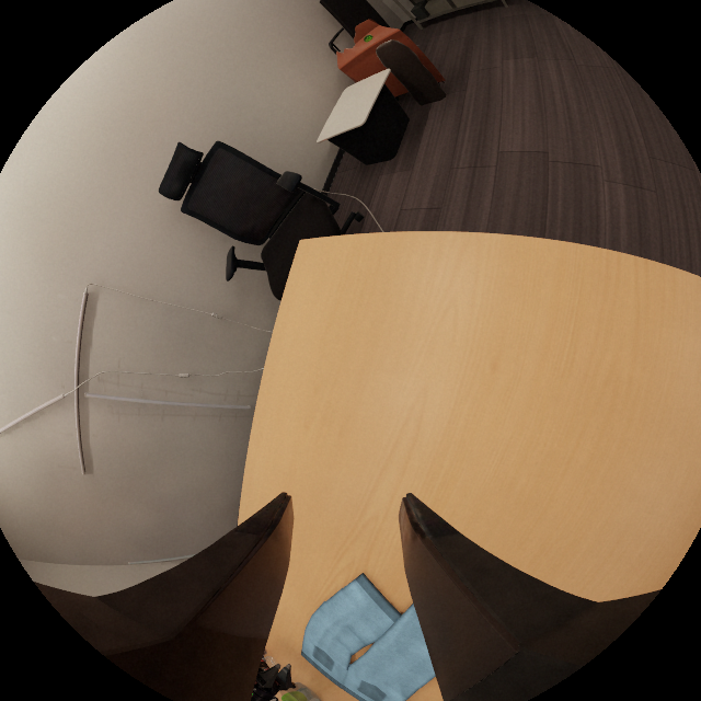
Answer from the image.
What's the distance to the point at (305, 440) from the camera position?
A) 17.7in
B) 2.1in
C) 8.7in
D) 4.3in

A

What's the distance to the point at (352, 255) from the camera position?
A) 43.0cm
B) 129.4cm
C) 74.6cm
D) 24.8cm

A

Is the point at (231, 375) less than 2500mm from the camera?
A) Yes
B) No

A

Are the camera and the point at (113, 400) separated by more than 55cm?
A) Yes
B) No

A

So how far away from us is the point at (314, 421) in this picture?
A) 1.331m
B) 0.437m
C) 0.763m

B

